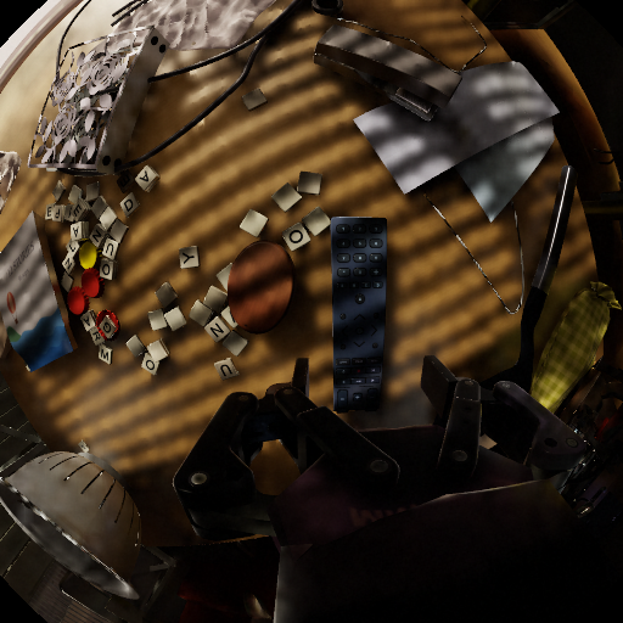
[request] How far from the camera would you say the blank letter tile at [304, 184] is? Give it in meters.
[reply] around 0.213 m
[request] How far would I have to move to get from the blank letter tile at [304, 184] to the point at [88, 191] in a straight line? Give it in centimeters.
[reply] around 23.0 cm
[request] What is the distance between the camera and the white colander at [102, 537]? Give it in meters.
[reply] around 0.185 m
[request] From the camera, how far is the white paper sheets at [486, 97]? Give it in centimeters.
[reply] around 18.0 cm
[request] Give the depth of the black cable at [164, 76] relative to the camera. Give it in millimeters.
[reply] around 175 mm
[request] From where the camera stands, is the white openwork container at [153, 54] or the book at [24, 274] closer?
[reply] the white openwork container
